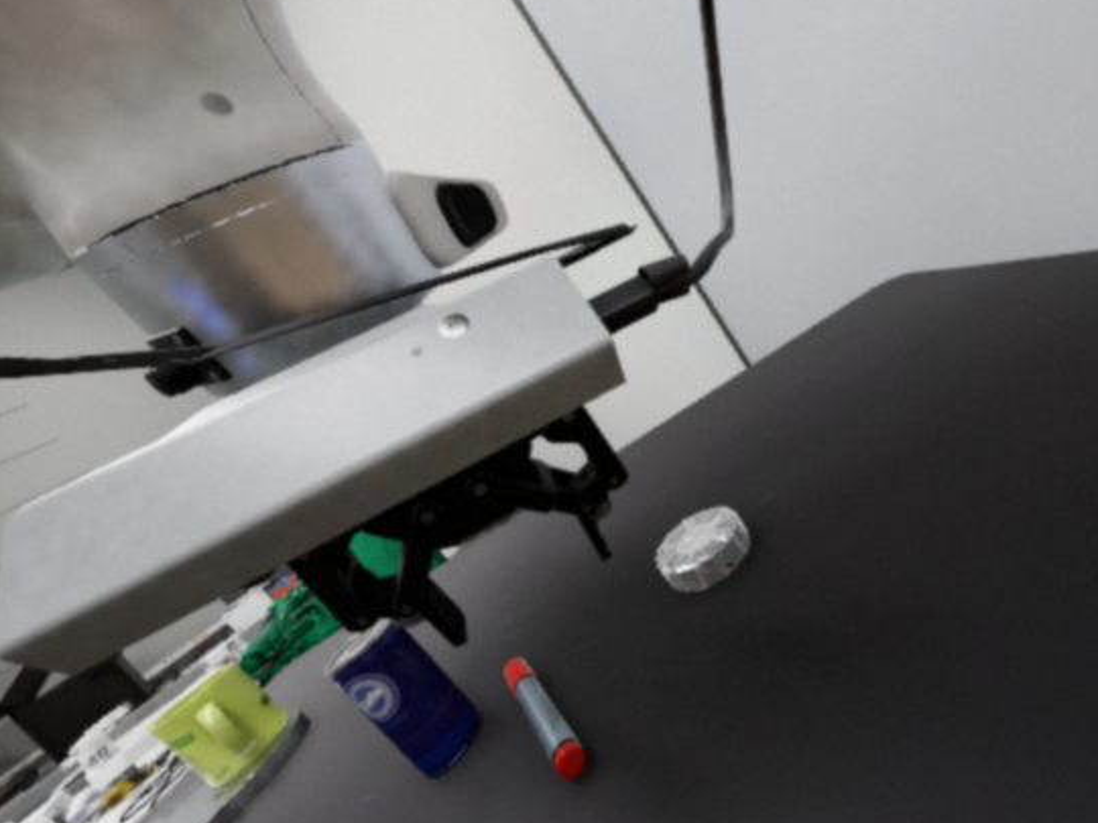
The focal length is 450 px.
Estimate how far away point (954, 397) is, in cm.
32.7
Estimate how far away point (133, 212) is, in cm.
10.6
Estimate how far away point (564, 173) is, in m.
1.209
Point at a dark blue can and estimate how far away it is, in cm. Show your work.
Pixel: (399, 677)
Endpoints: (350, 638), (465, 752)
Span in pixels = sqrt((465 - 350)^2 + (752 - 638)^2) = 162 px
Actual span ≈ 11.7 cm
Depth = focal length * actual span / span in pixels = 450 * 11.7 / 162 = 32.5 cm
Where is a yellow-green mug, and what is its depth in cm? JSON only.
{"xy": [224, 720], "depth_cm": 47.5}
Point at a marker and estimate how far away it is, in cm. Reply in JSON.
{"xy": [547, 734], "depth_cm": 25.6}
